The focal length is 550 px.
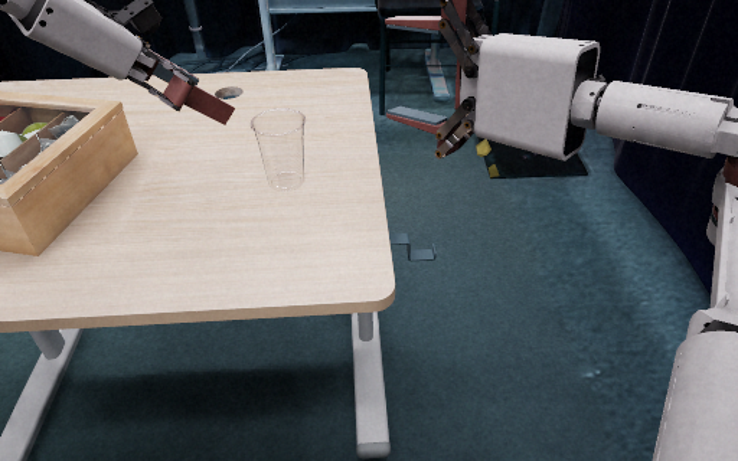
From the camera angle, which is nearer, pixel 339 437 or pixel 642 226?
pixel 339 437

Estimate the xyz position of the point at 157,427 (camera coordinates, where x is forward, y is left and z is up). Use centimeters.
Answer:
(121.1, 46.4, -43.2)

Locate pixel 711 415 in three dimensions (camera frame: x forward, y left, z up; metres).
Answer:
(0.234, -0.145, -0.079)

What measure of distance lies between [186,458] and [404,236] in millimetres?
775

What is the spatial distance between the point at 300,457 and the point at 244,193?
667mm

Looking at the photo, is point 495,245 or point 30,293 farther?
point 495,245

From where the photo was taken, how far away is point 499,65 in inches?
17.13

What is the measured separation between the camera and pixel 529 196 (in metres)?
1.832

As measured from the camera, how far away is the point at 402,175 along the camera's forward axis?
6.376 ft

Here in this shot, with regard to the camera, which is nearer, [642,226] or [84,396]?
[84,396]

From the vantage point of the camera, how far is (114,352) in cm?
137.1

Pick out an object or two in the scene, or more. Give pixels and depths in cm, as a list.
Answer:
- clear plastic cup [284,166]: 71.0 cm

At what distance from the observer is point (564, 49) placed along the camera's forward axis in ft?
1.311

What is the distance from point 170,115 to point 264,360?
2.197 feet

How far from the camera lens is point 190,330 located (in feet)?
4.657

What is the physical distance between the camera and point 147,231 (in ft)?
2.236

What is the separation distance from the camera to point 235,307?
58.2 cm

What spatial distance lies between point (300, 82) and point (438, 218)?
863mm
